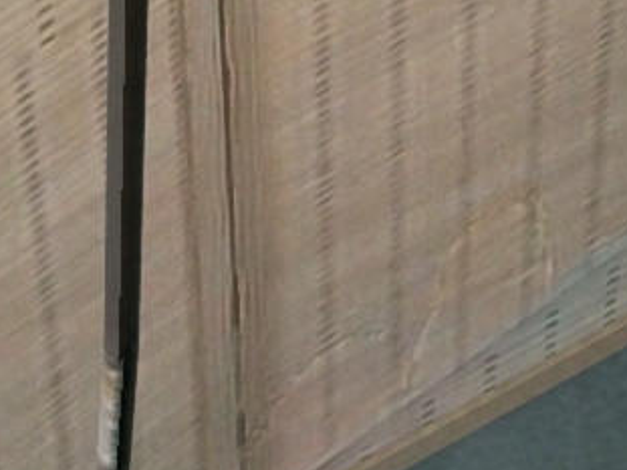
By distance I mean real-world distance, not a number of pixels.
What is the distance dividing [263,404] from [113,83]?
1.093 meters

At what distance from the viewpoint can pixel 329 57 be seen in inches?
98.81

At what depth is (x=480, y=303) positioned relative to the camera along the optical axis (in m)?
2.859

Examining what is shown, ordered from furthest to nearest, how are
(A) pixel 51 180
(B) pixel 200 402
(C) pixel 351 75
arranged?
(B) pixel 200 402, (C) pixel 351 75, (A) pixel 51 180

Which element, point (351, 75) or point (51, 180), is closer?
point (51, 180)

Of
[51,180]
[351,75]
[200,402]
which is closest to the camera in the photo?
[51,180]

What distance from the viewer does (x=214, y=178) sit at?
8.234 feet

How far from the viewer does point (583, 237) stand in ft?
9.456

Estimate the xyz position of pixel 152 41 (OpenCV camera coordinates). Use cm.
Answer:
(-10.6, -12.8, 236.4)

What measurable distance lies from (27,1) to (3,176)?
148 mm

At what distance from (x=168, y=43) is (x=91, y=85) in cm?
6.7

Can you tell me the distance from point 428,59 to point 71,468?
0.398 m

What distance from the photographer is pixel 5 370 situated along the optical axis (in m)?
2.483

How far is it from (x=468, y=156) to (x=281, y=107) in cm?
23.4

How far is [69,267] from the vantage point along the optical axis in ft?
8.070

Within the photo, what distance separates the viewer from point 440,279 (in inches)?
110.18

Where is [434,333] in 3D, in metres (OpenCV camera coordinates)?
(0.096, 0.078, 2.849)

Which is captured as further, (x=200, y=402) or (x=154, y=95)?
(x=200, y=402)

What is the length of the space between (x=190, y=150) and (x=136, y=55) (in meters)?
0.807

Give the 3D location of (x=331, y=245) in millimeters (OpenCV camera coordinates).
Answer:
(13, 7, 2675)

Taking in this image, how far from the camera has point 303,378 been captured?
2.780m

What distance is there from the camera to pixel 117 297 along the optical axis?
1820mm
